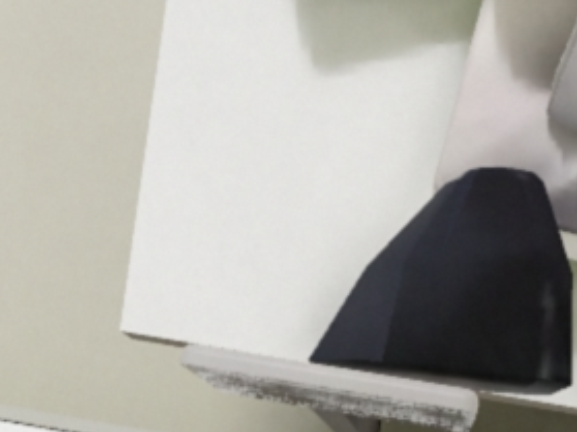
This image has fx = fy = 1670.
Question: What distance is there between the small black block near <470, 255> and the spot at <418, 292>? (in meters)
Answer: 0.015 m

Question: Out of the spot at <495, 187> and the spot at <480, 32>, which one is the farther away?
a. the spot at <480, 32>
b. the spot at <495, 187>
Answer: a

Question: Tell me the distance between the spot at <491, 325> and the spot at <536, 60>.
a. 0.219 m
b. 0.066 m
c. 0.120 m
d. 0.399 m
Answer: b

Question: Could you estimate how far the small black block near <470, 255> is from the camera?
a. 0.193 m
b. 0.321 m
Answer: b

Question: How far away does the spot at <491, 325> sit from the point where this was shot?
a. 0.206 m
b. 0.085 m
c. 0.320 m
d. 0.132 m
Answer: c

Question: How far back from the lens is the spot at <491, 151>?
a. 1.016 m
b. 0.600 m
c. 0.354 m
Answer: c

